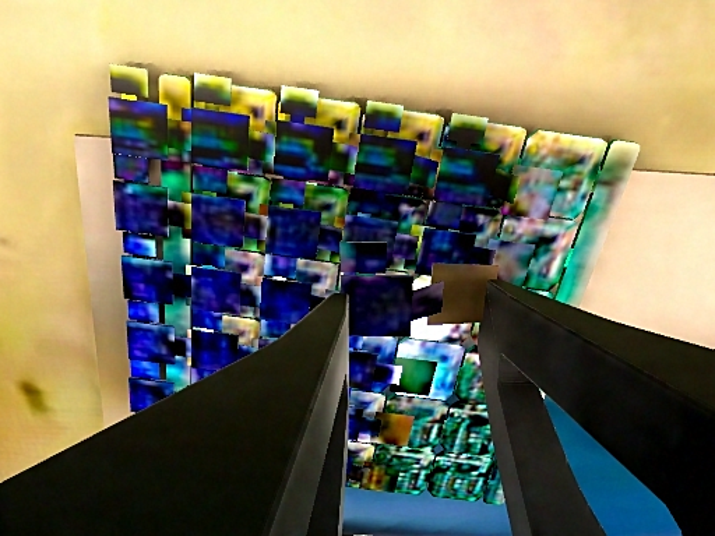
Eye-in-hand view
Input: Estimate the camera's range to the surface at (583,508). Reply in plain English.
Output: The surface at (583,508) has a depth from the camera of 7.8 cm.
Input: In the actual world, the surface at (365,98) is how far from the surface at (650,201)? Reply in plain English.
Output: Measured point to point, the surface at (365,98) and the surface at (650,201) are 6.8 cm apart.
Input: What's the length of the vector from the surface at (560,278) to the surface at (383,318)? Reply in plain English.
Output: The distance from the surface at (560,278) to the surface at (383,318) is 6.0 cm.
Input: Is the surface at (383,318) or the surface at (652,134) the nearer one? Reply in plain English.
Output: Between the surface at (383,318) and the surface at (652,134), the one more in the foreground is the surface at (383,318).
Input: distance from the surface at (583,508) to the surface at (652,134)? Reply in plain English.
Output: The distance of the surface at (583,508) from the surface at (652,134) is about 8.5 cm.
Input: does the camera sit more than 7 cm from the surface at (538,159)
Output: yes
